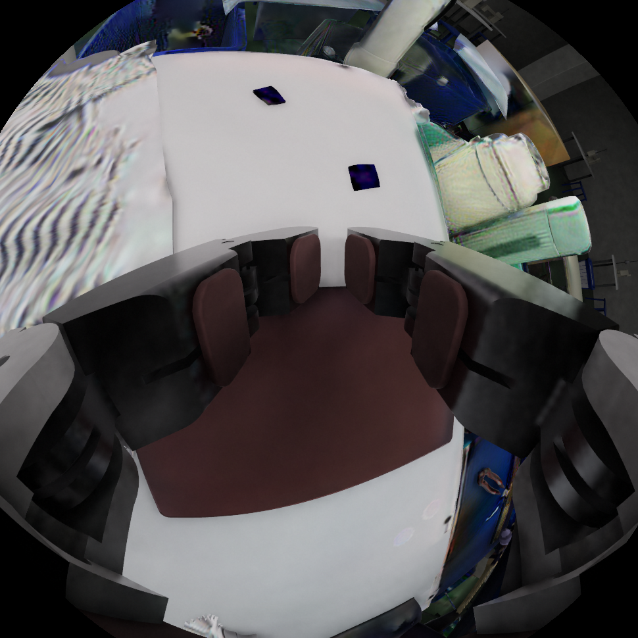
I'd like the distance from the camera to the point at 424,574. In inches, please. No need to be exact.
The point at 424,574 lies at roughly 8 in from the camera.
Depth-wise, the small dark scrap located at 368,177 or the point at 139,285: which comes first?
In this photo, of the small dark scrap located at 368,177 and the point at 139,285, the one closer to the camera is the point at 139,285.
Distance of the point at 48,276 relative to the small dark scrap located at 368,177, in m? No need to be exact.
The estimated distance from the point at 48,276 to the small dark scrap located at 368,177 is 0.23 m.
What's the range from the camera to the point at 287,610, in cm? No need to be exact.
The point at 287,610 is at a depth of 14 cm.
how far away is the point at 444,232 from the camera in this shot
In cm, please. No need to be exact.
Along the camera's viewing axis, the point at 444,232 is 21 cm out.
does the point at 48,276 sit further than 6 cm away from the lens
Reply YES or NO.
YES.
